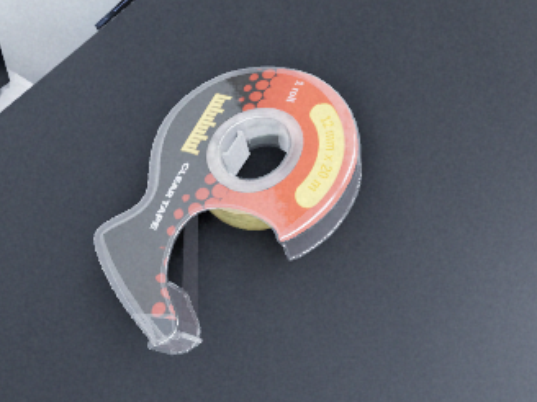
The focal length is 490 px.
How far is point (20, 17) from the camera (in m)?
0.599
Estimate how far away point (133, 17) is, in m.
0.222
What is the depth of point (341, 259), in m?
0.141
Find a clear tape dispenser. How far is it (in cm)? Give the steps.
Location: (198, 172)
Edge pixels: (111, 286), (342, 96)
Span in the image = sqrt((342 - 111)**2 + (286 - 96)**2) = 299 px
Real span ~ 8.6 cm
Distance = focal length * real span / span in the image = 490 * 8.6 / 299 = 14.1 cm
